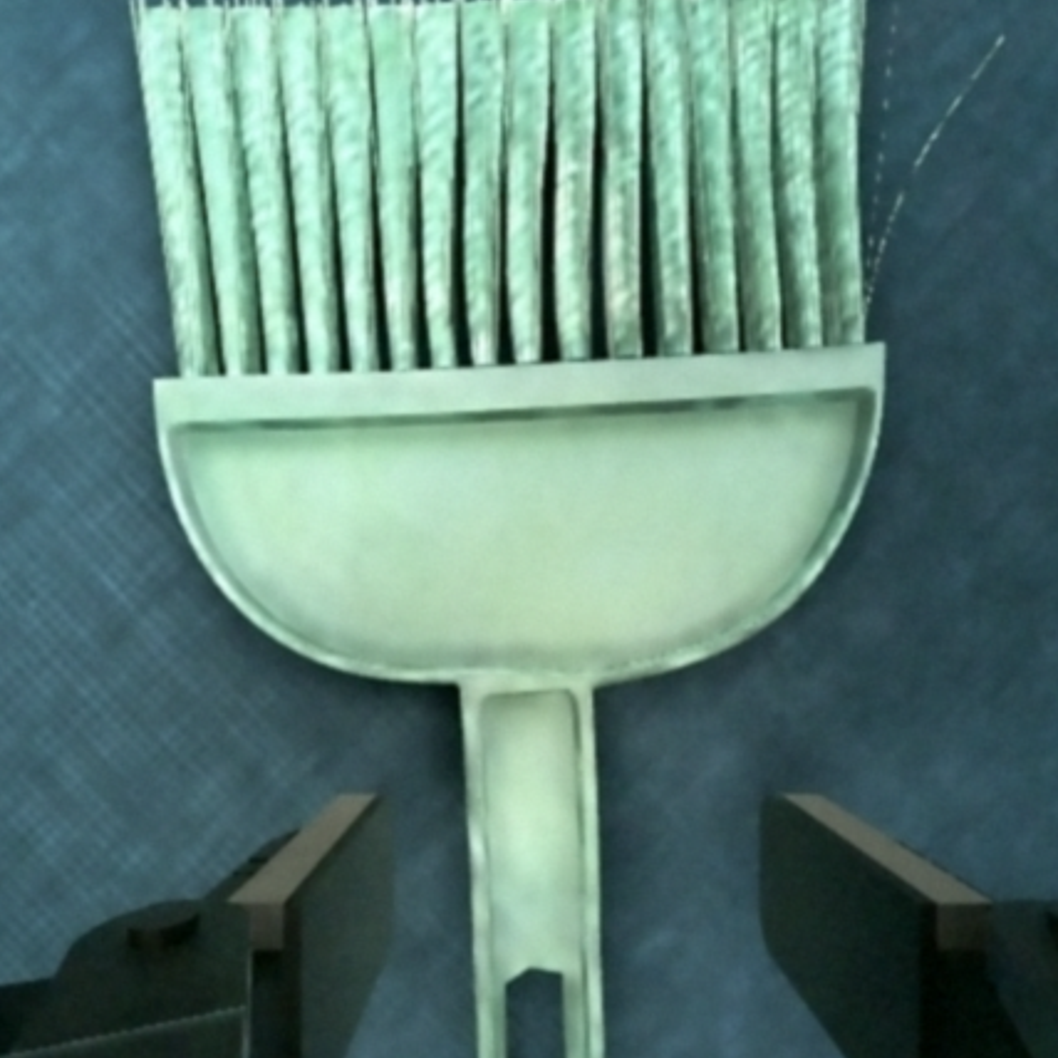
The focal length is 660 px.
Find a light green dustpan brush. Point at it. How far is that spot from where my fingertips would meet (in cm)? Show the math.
Where the fingertips would meet: pixel (579, 874), depth ≈ 9.1 cm
Light green dustpan brush: pixel (417, 541), depth ≈ 11.3 cm
Ahead = object depth − fingertip depth = 11.3 − 9.1 = 2.2 cm
Right of the fingertips ≈ -2.6 cm
Down from the fingertips ≈ -4.8 cm
Straight-line distance = √(ahead² + right² + down²) = √(2.2² + (-2.6)² + (-4.8)²) = 5.9 cm
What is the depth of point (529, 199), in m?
0.109
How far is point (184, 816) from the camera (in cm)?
12.0
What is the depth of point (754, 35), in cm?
11.0
